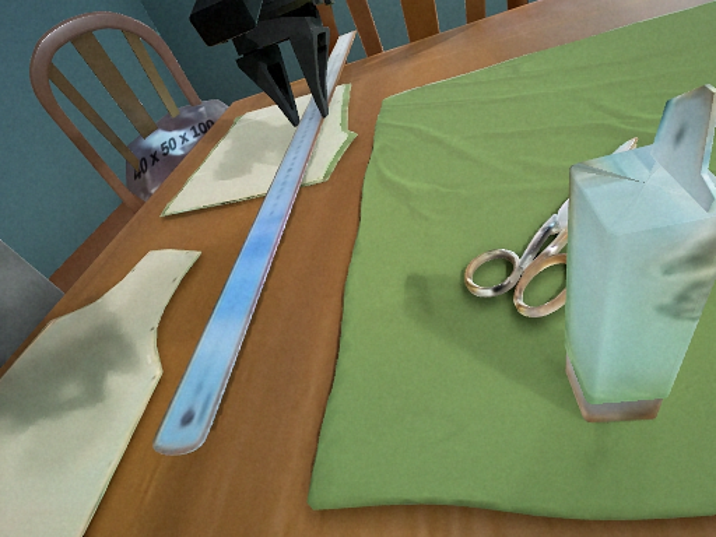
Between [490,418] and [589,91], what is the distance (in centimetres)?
34.2

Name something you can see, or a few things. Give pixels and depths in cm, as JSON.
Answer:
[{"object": "ruler", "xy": [228, 318], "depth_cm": 22.1}, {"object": "silver scissors", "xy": [526, 269], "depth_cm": 22.8}, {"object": "chair", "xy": [111, 81], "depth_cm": 119.6}, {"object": "pale rectangular block", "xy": [664, 200], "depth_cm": 9.9}]

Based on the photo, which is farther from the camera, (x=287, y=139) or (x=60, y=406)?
(x=287, y=139)

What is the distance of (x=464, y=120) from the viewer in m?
0.406

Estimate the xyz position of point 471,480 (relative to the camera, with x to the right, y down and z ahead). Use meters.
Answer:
(0.048, 0.090, 0.165)

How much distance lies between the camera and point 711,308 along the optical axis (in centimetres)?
18.5

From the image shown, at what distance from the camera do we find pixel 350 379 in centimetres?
22.1

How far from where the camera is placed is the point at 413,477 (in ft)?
0.567

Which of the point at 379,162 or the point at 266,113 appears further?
the point at 266,113

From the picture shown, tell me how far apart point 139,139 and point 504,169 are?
1.331 m

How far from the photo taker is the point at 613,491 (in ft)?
0.482

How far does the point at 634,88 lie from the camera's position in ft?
1.137

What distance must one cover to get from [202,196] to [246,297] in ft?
1.011

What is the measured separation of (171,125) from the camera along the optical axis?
4.230ft

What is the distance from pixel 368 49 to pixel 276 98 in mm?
571

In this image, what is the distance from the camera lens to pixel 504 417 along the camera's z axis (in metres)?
0.179

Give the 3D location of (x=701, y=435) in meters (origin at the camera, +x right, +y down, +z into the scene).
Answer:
(0.134, 0.065, 0.151)
